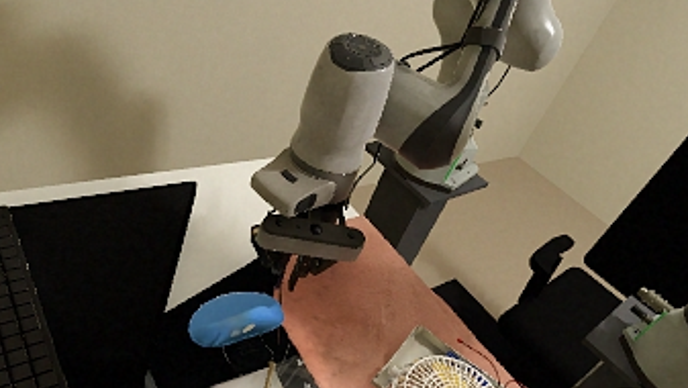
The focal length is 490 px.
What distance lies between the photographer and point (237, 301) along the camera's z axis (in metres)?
0.67

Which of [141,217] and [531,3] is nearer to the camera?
[141,217]

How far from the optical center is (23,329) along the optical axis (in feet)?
1.75

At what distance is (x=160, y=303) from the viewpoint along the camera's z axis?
2.108ft

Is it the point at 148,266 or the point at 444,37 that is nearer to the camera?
the point at 148,266

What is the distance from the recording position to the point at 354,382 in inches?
25.09

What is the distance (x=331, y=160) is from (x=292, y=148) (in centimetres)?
5.1

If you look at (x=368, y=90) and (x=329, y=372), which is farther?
(x=329, y=372)

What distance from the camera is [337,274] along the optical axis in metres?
0.79

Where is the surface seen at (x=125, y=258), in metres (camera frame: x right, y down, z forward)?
(-0.309, 0.091, 0.683)

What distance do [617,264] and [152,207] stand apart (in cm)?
141.1

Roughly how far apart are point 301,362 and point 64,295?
31.3cm

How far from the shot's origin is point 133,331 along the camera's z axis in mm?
598

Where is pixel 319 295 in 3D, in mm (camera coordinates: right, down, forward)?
(-38, 156, 743)

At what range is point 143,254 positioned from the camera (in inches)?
27.52

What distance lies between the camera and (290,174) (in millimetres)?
545

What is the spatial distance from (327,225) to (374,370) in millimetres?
241
